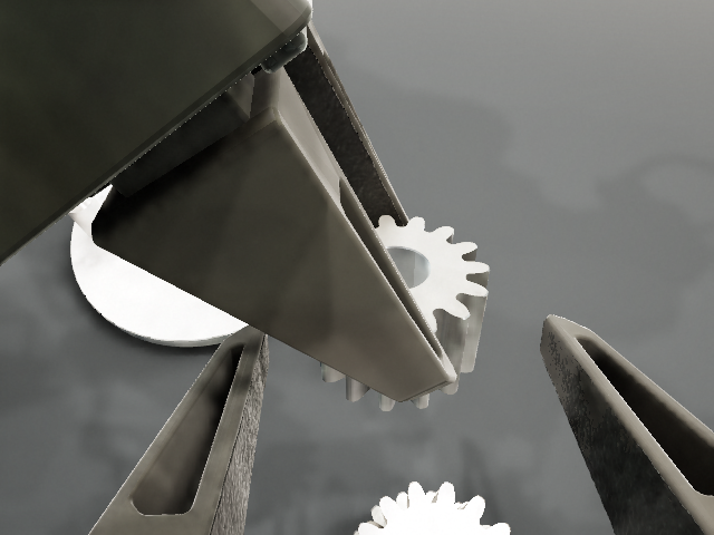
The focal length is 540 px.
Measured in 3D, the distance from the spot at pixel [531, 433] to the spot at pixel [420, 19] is 264 mm.
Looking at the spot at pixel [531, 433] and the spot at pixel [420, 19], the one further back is the spot at pixel [420, 19].
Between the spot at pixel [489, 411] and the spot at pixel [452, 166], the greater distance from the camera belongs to the spot at pixel [452, 166].
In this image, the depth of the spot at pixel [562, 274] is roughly 252 mm.
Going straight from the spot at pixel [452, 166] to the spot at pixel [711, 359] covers 149 mm.
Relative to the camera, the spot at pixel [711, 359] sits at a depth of 228 mm.
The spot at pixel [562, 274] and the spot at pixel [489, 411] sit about 76 mm from each other.
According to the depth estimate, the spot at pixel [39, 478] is 222 mm from the camera.
